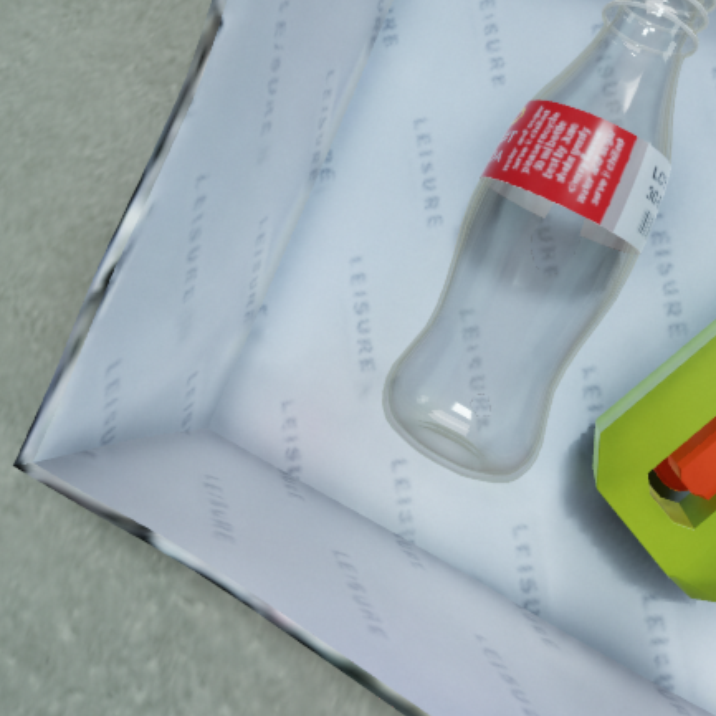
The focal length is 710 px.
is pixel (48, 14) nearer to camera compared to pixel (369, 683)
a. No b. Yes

a

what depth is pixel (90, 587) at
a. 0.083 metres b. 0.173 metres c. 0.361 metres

b

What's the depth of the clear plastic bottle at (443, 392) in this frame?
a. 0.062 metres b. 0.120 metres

b

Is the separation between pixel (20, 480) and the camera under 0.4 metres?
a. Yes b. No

a

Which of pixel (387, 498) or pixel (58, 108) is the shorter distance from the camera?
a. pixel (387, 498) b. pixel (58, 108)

a

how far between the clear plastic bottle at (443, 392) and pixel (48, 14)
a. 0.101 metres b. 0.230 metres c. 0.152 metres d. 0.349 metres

c

